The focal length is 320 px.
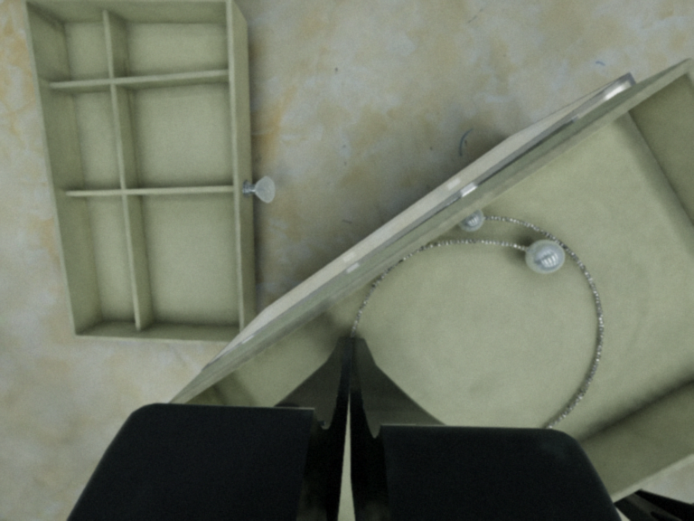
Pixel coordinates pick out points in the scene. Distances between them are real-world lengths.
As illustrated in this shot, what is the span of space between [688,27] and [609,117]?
22.0 centimetres

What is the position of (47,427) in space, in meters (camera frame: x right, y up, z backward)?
(-0.269, -0.150, -0.285)

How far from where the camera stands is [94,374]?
276 mm

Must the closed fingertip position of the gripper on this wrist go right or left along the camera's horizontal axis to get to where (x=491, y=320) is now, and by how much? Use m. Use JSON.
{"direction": "right", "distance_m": 0.064}

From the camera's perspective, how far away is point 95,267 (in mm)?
254

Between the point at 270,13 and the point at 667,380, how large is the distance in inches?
12.63

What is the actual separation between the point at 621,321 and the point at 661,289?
0.021 metres

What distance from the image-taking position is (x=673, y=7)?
22.0 cm

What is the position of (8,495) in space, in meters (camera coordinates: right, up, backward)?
(-0.316, -0.219, -0.296)

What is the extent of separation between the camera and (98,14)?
0.684 ft

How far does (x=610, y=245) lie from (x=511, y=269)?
43mm

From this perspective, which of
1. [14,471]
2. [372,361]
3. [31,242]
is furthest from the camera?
[14,471]

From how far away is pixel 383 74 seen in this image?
233mm

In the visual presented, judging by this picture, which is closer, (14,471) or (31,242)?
(31,242)

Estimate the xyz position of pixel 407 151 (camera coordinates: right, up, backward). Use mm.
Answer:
(46, 82, -240)

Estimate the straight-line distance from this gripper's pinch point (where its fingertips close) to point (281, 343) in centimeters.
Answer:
3.5

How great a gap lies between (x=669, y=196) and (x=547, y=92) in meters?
0.135

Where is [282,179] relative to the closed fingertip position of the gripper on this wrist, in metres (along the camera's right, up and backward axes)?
(-0.052, 0.093, -0.106)

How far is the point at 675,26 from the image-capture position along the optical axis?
221 millimetres

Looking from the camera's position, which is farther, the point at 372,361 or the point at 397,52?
the point at 397,52

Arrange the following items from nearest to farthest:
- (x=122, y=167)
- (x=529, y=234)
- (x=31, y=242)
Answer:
1. (x=529, y=234)
2. (x=122, y=167)
3. (x=31, y=242)

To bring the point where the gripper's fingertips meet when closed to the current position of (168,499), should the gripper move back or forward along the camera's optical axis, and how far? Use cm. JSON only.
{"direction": "back", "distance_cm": 11.4}

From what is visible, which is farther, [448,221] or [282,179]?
[282,179]

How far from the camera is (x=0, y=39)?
9.46 inches

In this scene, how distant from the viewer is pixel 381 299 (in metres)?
0.145

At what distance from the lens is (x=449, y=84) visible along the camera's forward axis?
23.2 centimetres

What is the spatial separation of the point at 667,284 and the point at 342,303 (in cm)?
14.3
